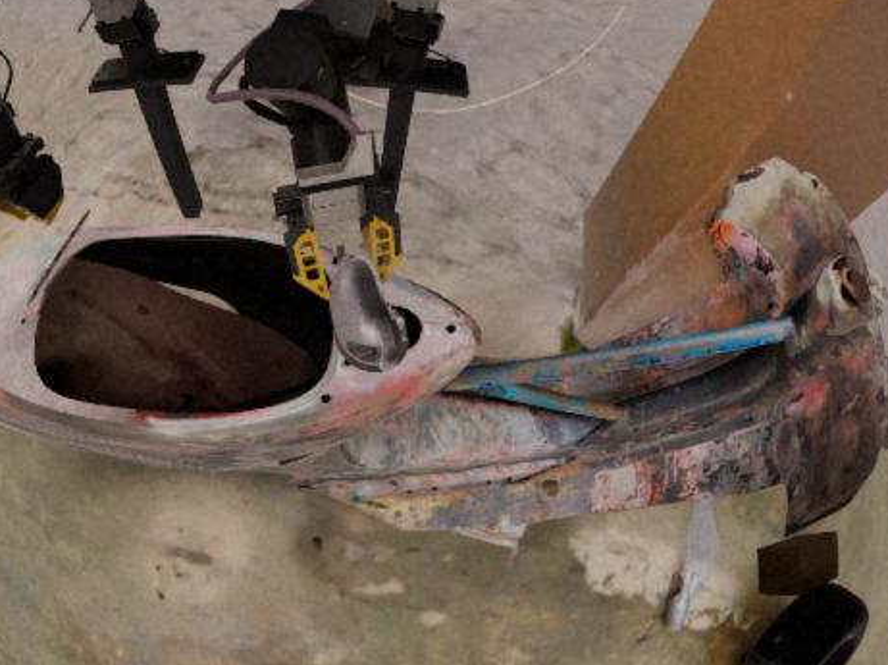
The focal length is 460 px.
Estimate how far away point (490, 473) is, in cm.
87.2
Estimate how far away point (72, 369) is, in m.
0.516
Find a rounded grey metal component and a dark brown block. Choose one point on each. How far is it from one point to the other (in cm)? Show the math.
Rounded grey metal component: pixel (361, 305), depth ≈ 36.3 cm
Dark brown block: pixel (798, 571), depth ≈ 80.8 cm
Offset across the image ≈ 121.2 cm
Depth offset = 80.8 − 36.3 = 44.5 cm
Straight-line distance = √(offset across the image² + depth offset²) = √(121.2² + 44.5²) = 129.1 cm
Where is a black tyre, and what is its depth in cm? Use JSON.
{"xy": [821, 640], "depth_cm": 60.1}
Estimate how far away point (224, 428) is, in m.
0.381
